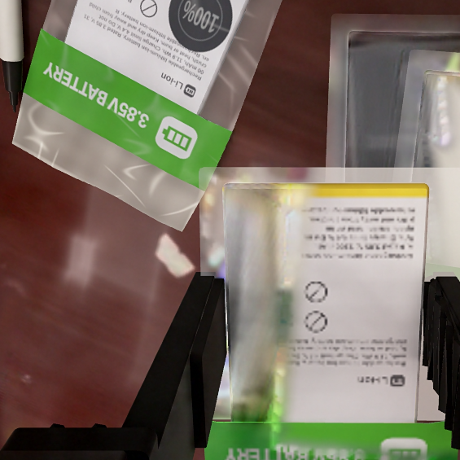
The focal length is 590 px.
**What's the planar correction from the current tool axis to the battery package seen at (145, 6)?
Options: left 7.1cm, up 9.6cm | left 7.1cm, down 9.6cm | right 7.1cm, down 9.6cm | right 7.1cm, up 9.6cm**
left 7.1cm, up 9.6cm

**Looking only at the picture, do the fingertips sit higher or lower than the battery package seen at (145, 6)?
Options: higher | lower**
lower

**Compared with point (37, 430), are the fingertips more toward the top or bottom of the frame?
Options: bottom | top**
top

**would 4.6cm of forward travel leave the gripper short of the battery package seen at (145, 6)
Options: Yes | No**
Yes

